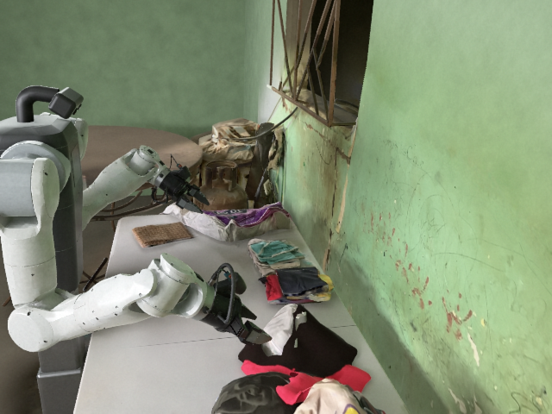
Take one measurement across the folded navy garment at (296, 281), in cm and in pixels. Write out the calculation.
Physical size ~ 13.9 cm
Opposite edges: (279, 283), (322, 279)
Size in the image = sqrt((322 - 279)**2 + (283 - 279)**2) = 43 px
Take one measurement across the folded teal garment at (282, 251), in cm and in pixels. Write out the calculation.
Physical size ~ 16.6 cm
Opposite edges: (253, 253), (299, 251)
Size in the image = sqrt((299 - 253)**2 + (253 - 251)**2) = 46 px
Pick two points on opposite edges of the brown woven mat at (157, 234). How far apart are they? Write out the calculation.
Physical size ~ 21.0 cm
Opposite edges: (135, 238), (188, 229)
Size in the image = sqrt((188 - 135)**2 + (238 - 229)**2) = 54 px
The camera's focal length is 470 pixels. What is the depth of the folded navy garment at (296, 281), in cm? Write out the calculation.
Distance = focal length * physical size / size in the image = 470 * 13.9 / 43 = 151.9 cm
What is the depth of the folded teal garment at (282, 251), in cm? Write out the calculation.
Distance = focal length * physical size / size in the image = 470 * 16.6 / 46 = 169.6 cm
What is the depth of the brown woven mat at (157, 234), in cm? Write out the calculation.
Distance = focal length * physical size / size in the image = 470 * 21.0 / 54 = 182.8 cm
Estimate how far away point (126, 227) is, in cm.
190.1
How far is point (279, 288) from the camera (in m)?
1.468
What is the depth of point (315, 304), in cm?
144.2
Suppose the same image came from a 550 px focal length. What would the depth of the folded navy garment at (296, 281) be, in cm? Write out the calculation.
Distance = focal length * physical size / size in the image = 550 * 13.9 / 43 = 177.8 cm
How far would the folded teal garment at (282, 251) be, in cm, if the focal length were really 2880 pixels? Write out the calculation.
Distance = focal length * physical size / size in the image = 2880 * 16.6 / 46 = 1039.3 cm
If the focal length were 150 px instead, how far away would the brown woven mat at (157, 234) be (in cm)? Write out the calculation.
Distance = focal length * physical size / size in the image = 150 * 21.0 / 54 = 58.3 cm
